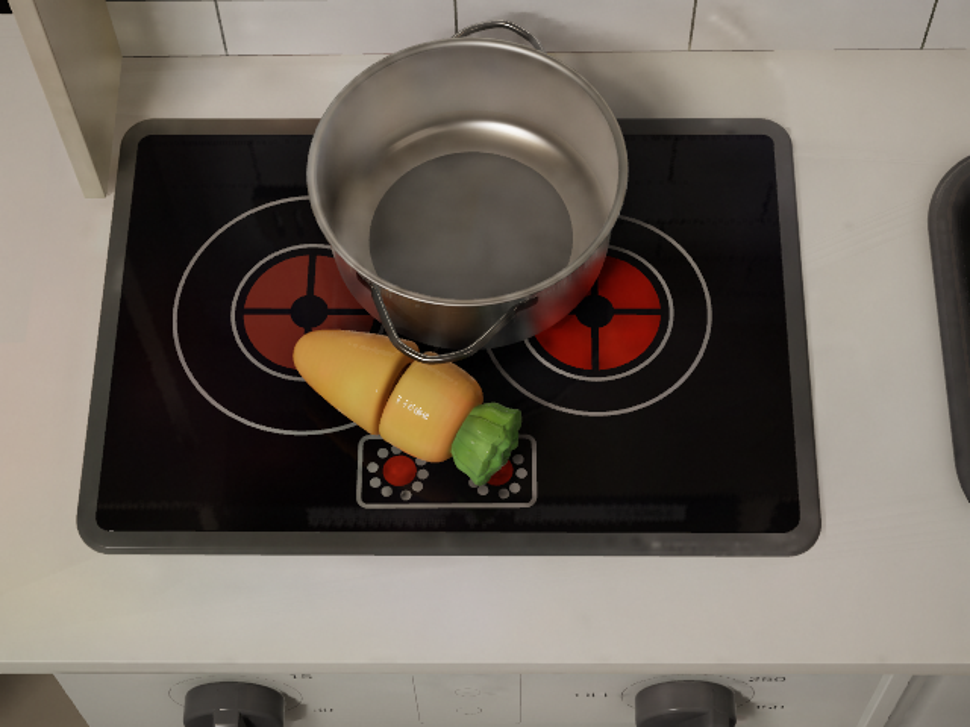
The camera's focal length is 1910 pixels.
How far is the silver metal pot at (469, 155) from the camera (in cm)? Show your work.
Actual size ≈ 12.3 cm
Opposite edges: (411, 47), (539, 333)
Size in the image = sqrt((539 - 411)^2 + (333 - 47)^2) = 313 px
Depth = focal length * actual size / size in the image = 1910 * 12.3 / 313 = 75.1 cm
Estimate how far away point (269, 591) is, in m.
0.700
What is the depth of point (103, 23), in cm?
77.7
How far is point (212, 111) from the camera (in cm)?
79.9
